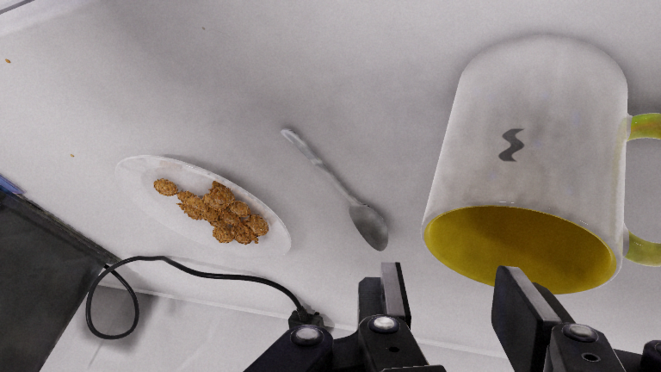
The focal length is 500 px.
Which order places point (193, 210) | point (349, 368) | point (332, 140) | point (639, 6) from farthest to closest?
point (193, 210)
point (332, 140)
point (639, 6)
point (349, 368)

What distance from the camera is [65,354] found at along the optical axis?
1.026 metres

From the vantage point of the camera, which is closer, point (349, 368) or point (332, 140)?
point (349, 368)

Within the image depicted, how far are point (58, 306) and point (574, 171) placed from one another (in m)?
0.797

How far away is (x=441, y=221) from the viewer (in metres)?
0.249

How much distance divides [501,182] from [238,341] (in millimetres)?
733

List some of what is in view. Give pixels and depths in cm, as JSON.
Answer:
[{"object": "silver spoon", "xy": [378, 235], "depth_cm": 43.7}, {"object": "black power cord", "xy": [299, 319], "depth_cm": 73.0}, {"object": "white mug", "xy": [526, 159], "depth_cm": 19.6}]

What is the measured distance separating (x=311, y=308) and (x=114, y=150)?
38.0 cm

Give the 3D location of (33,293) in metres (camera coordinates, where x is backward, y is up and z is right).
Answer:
(-0.739, -0.159, -0.440)

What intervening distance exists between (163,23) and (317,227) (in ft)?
0.817

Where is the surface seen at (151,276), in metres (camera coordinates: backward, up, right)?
(-0.904, -0.165, -0.326)

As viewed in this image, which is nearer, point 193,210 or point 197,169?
point 197,169

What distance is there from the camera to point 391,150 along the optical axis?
34.6cm

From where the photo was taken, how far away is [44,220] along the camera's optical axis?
75.2 centimetres

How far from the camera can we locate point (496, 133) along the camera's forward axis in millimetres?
209

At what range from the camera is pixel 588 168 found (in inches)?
7.67

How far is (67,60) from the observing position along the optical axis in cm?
38.3

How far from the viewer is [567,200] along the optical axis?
185mm
